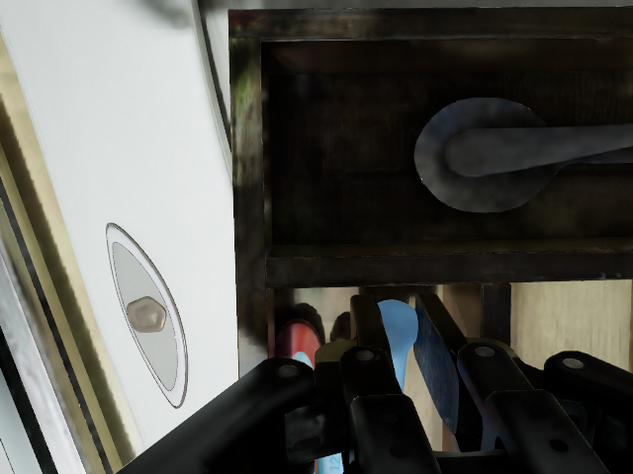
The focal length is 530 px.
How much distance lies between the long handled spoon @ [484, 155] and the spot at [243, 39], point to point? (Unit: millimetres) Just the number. 85
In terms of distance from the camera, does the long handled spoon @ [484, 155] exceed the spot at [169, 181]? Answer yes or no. no
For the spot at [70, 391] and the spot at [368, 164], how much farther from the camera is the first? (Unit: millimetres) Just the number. 113
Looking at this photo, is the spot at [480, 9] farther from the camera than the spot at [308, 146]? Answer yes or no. no
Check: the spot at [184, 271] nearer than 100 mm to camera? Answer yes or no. no
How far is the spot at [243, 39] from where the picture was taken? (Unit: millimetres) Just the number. 144
